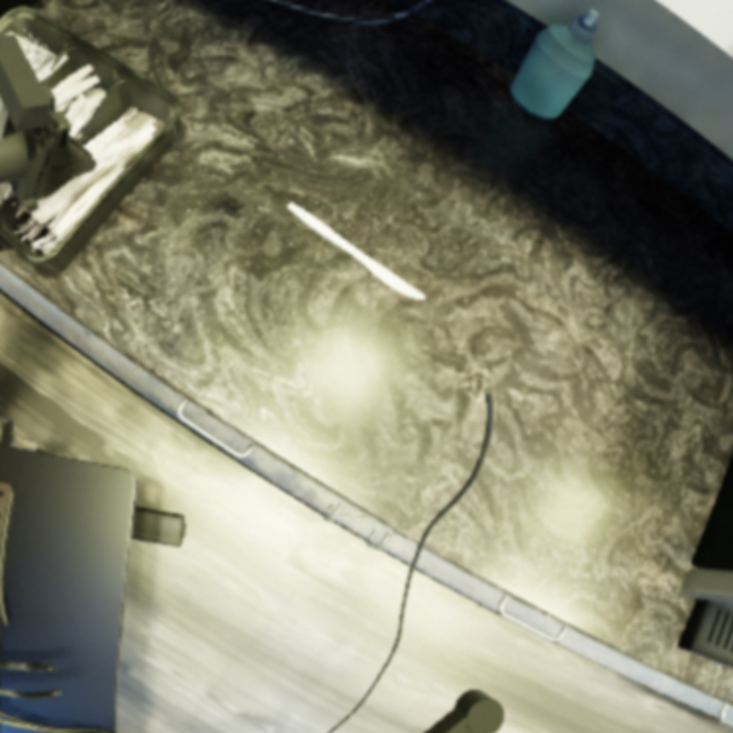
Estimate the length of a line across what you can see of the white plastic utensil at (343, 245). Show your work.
True span ≈ 18.6 cm
Endpoints: (288, 206), (419, 299)
Span in pixels = √((419 - 288)² + (299 - 206)²) = 161 px
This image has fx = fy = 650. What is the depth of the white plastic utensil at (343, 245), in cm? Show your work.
Depth = focal length × true span / span in pixels = 650 × 18.6 / 161 = 75.1 cm
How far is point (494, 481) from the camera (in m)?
0.698
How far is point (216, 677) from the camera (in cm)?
125.3
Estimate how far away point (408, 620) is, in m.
1.376
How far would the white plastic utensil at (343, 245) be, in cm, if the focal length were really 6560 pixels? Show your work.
Depth = focal length × true span / span in pixels = 6560 × 18.6 / 161 = 757.9 cm
